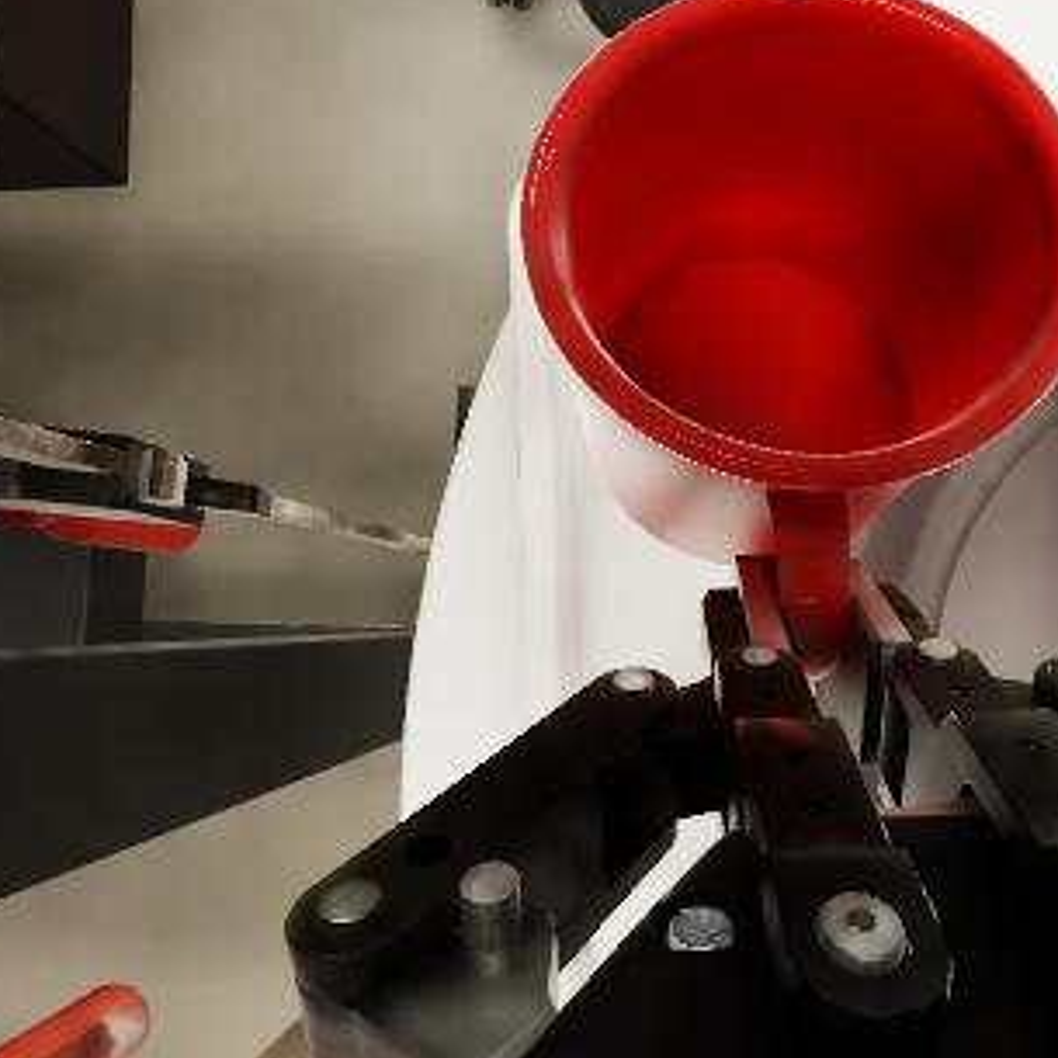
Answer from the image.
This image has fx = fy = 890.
The camera is separated from the red cup at pixel (789,359) by 21.7 cm.
The breadth of the red cup at pixel (789,359) is about 8.9 cm.
